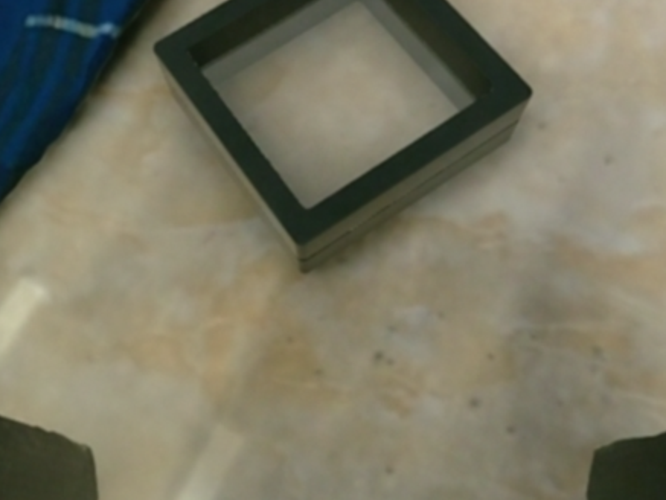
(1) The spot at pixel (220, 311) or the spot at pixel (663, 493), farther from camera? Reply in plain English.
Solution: It's the spot at pixel (220, 311).
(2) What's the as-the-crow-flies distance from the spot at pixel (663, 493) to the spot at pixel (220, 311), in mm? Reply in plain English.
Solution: Straight line: 106 millimetres.
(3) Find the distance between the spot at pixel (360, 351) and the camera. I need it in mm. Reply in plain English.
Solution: The depth is 162 millimetres.
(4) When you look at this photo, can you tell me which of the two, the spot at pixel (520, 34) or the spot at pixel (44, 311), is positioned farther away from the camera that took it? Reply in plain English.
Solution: It would be the spot at pixel (520, 34).
